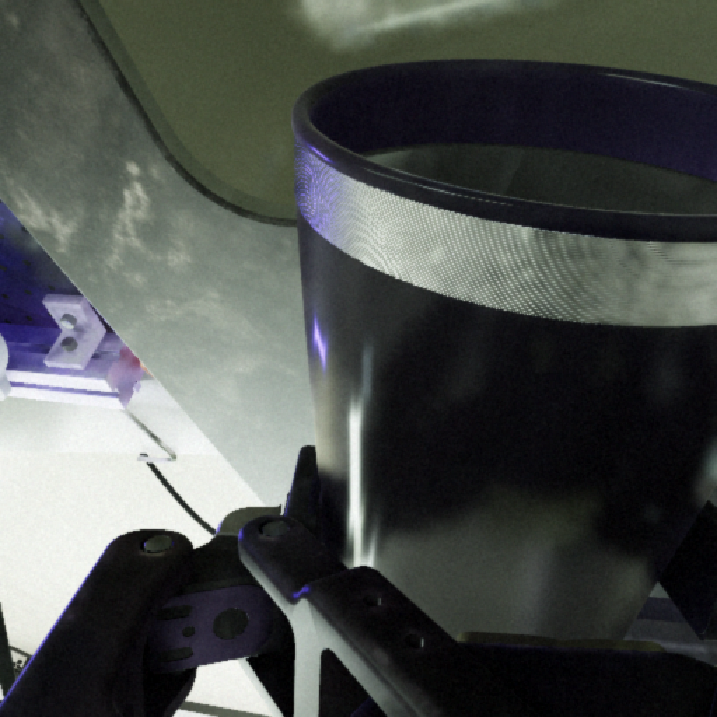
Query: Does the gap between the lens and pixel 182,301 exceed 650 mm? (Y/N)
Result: N.
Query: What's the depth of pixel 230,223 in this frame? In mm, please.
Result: 250 mm.
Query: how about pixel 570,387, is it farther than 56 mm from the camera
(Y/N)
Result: Y.
